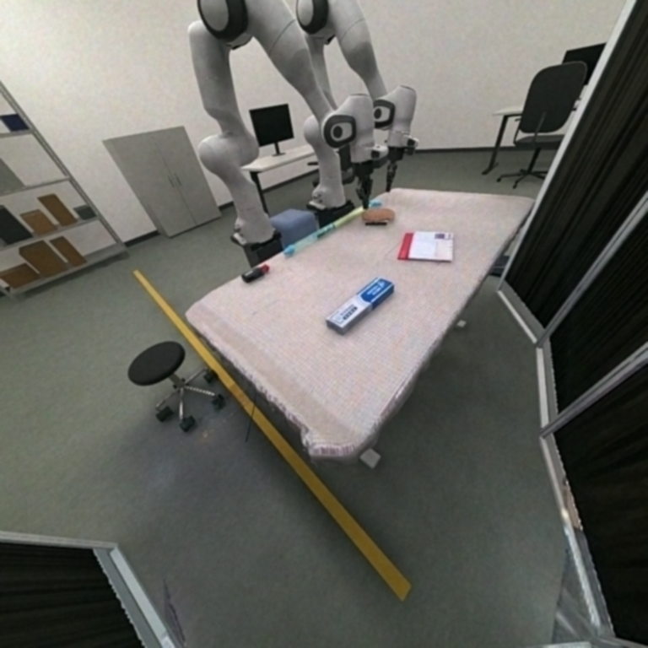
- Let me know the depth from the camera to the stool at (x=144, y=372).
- about 1.091 m
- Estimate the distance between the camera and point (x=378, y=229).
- about 1.034 m
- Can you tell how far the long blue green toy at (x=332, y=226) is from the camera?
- about 1.068 m
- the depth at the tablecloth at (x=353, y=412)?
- about 0.444 m
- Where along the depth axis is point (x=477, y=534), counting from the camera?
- about 0.801 m
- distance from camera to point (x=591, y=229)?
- about 0.976 m
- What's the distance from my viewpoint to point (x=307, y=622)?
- about 0.715 m
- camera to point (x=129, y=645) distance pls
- about 0.623 m
